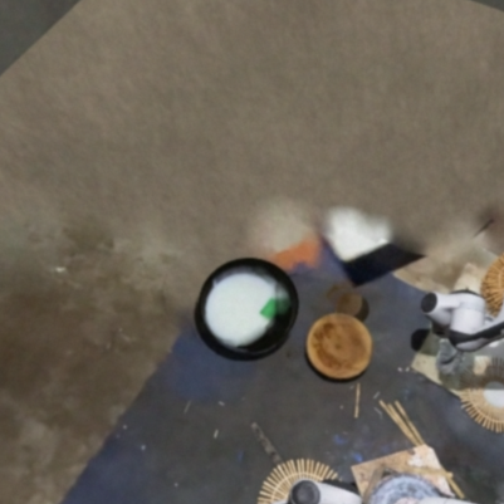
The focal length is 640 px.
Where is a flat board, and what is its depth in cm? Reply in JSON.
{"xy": [370, 473], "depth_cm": 192.4}
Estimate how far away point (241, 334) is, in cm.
231.1
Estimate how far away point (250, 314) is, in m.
2.349
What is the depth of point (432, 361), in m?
2.242
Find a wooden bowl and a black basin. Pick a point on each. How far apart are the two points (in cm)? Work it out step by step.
Wooden bowl: at (346, 348), depth ≈ 222.7 cm
Black basin: at (245, 303), depth ≈ 237.3 cm
Offset in the image plane ≈ 37.1 cm
Depth offset = 237.3 - 222.7 = 14.6 cm
Straight-line distance = sqrt(offset in the image plane^2 + depth offset^2) = sqrt(37.1^2 + 14.6^2) = 39.9 cm
